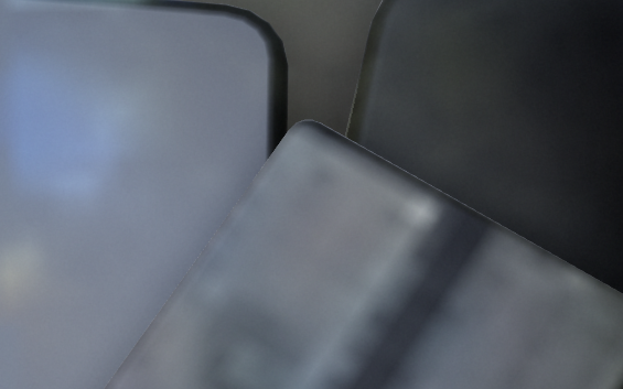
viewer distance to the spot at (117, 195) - 19.6 in
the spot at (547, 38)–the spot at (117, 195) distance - 3.4 in
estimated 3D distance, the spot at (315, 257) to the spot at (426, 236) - 0.7 in
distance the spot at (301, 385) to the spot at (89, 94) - 3.1 in
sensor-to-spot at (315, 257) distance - 18.4 in
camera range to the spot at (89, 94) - 19.9 in
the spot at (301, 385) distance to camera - 17.9 in
